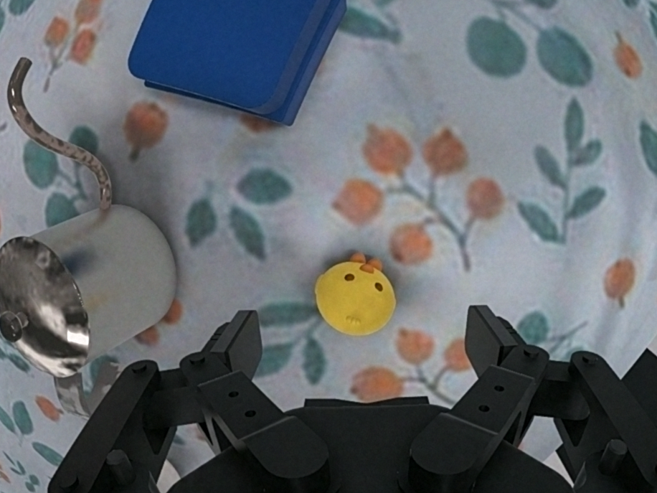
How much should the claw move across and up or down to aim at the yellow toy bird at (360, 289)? Approximately 0.0 in left and 0.5 in up.
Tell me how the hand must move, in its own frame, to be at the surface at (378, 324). It needs 0.3 in right, 0.1 in down and 0.2 in forward.
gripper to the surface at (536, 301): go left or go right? I'd say right.
